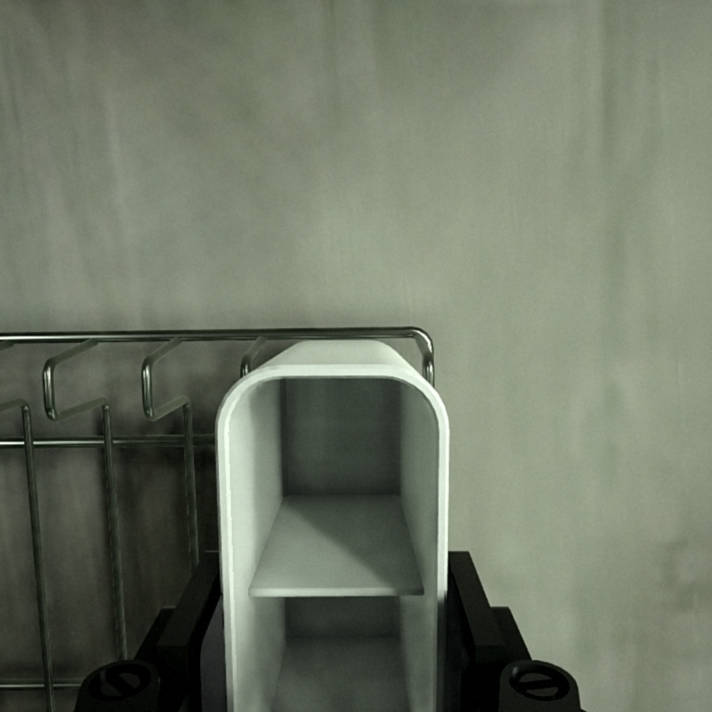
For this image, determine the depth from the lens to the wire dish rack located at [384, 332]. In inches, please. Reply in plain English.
Measured from the camera, the wire dish rack located at [384, 332] is 8.0 in away.
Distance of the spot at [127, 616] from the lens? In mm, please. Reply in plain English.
The camera sees the spot at [127, 616] at a depth of 239 mm.
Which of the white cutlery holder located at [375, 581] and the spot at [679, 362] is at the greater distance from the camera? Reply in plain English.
Comparing how far the white cutlery holder located at [375, 581] and the spot at [679, 362] are from the camera, the farther is the spot at [679, 362].
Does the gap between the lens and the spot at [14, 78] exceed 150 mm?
yep
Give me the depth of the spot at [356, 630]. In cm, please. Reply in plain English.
The depth of the spot at [356, 630] is 21.7 cm.
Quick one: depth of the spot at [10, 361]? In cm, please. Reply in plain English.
The spot at [10, 361] lies at roughly 22.7 cm from the camera.
